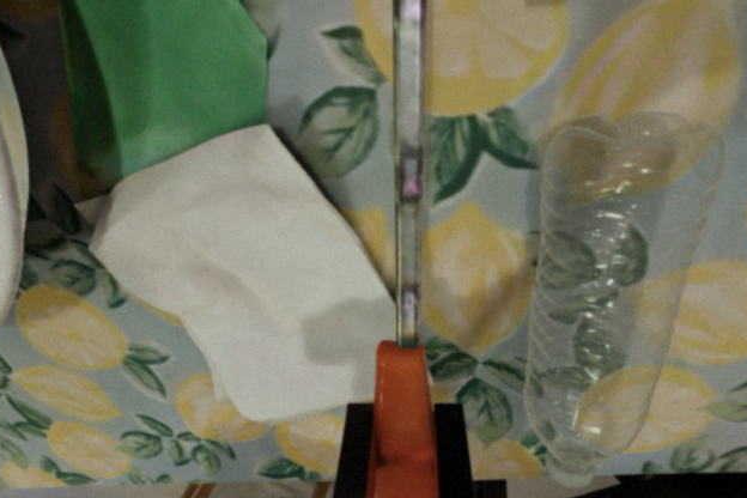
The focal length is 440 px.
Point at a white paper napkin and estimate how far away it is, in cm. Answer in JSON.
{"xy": [266, 284], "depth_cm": 24.2}
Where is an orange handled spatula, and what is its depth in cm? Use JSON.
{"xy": [414, 459], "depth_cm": 11.4}
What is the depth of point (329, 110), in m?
0.202
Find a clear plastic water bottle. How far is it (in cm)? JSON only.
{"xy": [615, 345], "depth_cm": 17.6}
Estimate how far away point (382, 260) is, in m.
0.241
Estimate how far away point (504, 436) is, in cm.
30.2
